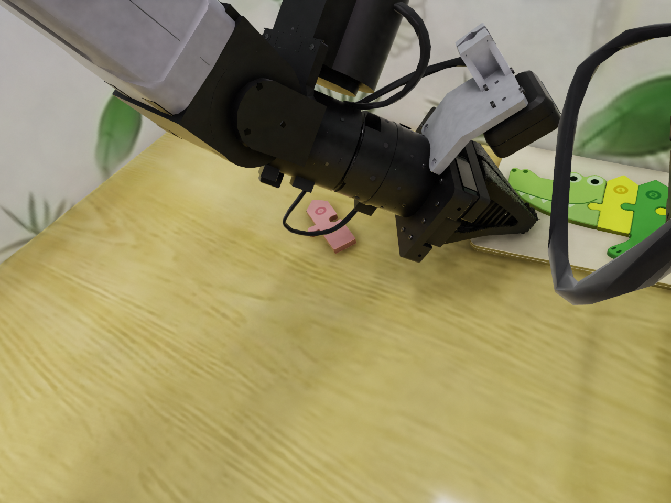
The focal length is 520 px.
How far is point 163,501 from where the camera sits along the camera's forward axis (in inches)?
12.55

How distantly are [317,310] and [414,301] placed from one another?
74 millimetres

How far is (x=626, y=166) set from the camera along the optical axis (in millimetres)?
425

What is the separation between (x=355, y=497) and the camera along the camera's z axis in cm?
29.7

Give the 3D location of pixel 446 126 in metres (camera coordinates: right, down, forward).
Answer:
(0.069, -0.078, 0.327)

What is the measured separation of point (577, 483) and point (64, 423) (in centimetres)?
33.6

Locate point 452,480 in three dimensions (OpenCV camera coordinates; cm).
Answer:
(6.6, 12.8, 29.2)

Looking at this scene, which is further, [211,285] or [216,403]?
[211,285]

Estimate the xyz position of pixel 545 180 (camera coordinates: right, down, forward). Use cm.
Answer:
(17.3, -5.8, 42.9)

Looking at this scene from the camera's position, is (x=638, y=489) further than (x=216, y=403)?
No

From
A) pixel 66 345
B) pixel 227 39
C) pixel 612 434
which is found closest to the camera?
pixel 227 39

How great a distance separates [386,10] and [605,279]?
260mm

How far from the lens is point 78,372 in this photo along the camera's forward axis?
1.323 ft

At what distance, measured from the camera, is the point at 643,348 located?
1.058ft

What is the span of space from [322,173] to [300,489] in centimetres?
19.0

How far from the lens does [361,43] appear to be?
305mm

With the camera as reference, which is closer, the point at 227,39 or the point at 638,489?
the point at 227,39

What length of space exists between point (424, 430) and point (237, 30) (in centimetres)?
24.3

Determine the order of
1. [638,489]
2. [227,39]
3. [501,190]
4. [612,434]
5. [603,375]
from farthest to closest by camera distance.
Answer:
[501,190], [603,375], [612,434], [638,489], [227,39]

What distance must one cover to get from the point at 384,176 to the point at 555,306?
149 millimetres

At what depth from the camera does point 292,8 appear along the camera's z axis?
300 mm

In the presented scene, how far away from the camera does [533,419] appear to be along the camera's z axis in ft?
1.01

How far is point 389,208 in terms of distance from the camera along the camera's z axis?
35.2 cm
